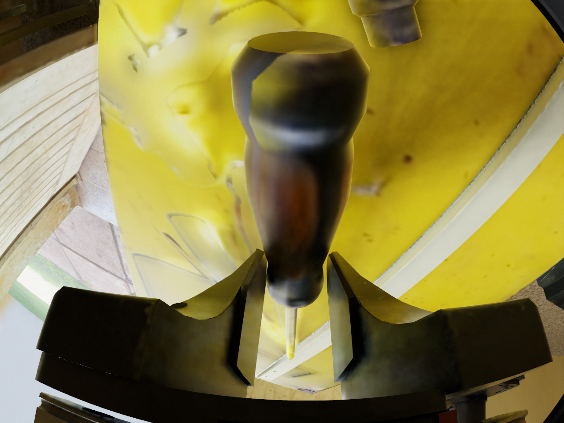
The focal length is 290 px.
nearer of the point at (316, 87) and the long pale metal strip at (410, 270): point at (316, 87)
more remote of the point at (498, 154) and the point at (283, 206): point at (498, 154)
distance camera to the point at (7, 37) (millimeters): 379
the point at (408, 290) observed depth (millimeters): 214
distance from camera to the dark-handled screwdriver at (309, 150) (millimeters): 74
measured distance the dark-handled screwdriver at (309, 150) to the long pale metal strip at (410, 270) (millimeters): 163
